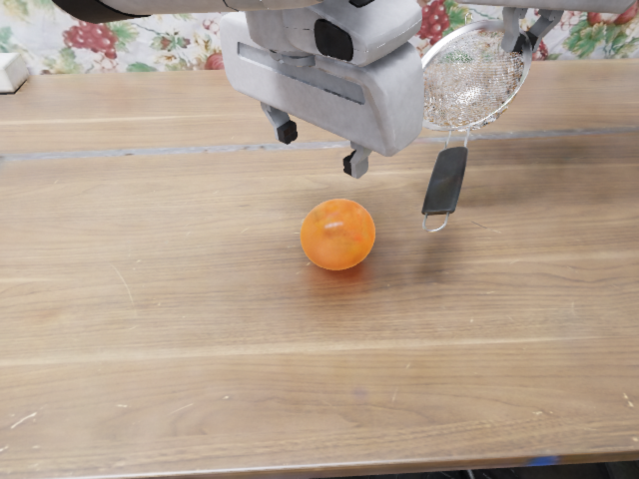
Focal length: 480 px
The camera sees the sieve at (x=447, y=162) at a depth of 470 mm.
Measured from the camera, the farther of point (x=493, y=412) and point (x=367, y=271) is point (x=367, y=271).
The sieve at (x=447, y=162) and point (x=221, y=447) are 332 mm apart.
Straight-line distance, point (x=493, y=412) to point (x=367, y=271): 193 mm.
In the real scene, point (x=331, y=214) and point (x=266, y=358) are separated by 159 mm, point to point.
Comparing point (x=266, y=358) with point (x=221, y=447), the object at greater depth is point (x=266, y=358).
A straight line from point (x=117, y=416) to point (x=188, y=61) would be 688 mm long.
